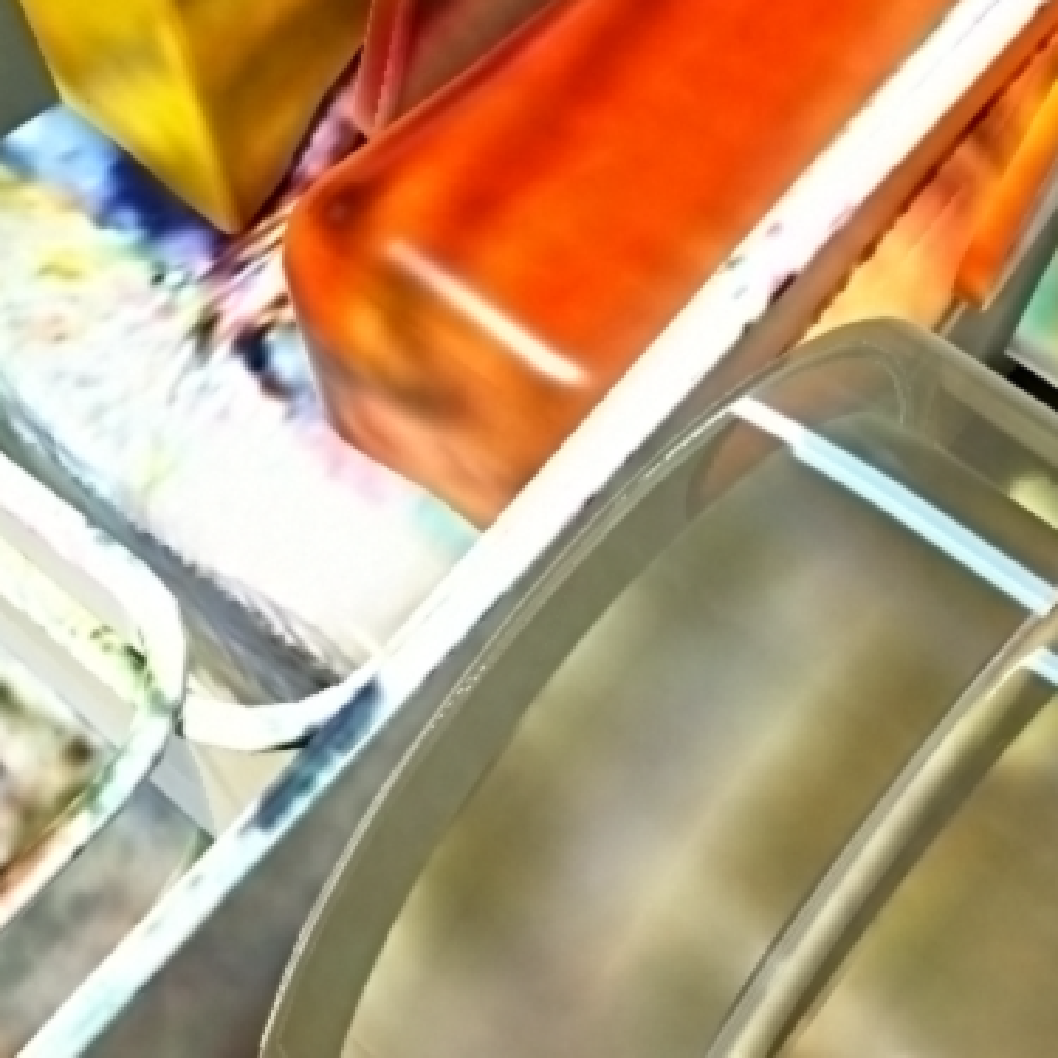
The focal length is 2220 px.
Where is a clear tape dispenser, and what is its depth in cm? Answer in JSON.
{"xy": [850, 475], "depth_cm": 11.6}
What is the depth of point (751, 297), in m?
0.136
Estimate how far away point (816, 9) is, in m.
0.154
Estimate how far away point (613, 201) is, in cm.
14.7
